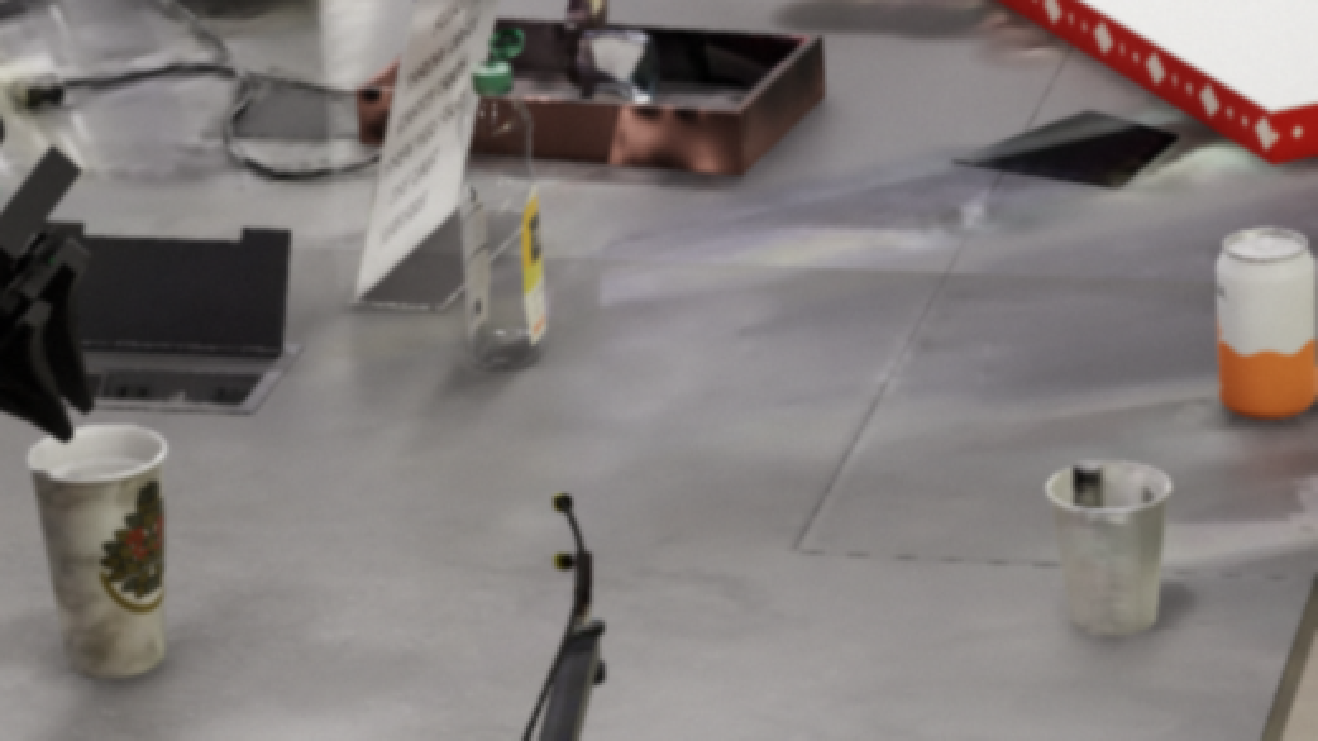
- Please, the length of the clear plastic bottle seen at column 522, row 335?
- 23 centimetres
